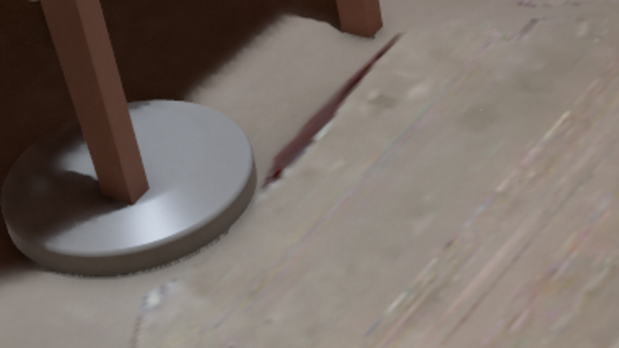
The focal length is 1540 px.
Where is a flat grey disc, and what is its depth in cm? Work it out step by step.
Pixel: (214, 161)
Endpoints: (6, 224), (252, 152)
Size in the image = sqrt((252 - 6)^2 + (224 - 152)^2) = 256 px
Actual size: about 21.5 cm
Distance = focal length * actual size / size in the image = 1540 * 21.5 / 256 = 129.3 cm
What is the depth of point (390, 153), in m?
1.299
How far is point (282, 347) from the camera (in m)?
1.137
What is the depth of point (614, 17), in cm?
139.0
